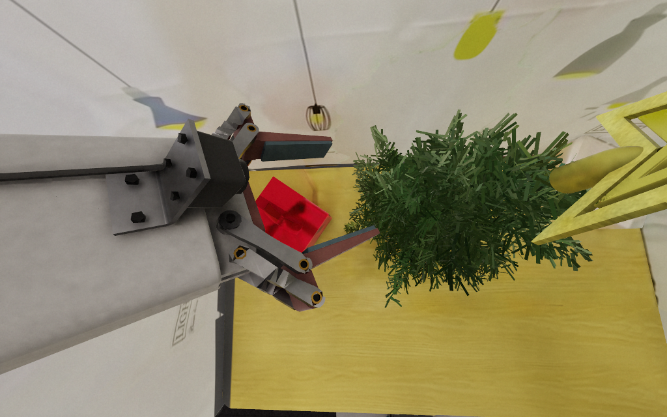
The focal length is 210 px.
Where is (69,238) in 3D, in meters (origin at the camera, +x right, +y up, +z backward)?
(-0.094, -0.011, -0.075)

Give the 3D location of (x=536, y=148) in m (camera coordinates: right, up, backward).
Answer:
(0.183, 0.054, -0.189)

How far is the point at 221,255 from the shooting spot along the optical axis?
0.103 m

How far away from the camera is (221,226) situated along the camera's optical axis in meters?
0.104

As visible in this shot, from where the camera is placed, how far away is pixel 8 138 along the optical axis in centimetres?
8.0

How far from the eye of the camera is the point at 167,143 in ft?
0.351

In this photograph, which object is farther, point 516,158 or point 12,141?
point 516,158

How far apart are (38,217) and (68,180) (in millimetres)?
17

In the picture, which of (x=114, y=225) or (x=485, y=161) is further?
(x=485, y=161)

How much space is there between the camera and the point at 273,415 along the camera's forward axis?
1184mm

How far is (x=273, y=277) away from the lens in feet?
0.345

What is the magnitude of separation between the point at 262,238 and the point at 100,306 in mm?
61

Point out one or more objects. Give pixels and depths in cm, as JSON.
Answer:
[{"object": "gold star tree topper", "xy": [638, 187], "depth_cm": 8.9}, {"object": "small green tree", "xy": [440, 214], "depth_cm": 23.5}]

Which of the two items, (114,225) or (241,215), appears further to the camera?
(241,215)

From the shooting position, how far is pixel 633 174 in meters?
0.094

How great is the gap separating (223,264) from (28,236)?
0.199 ft

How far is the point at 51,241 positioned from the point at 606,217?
223 millimetres

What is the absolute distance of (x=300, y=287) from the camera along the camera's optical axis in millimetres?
109
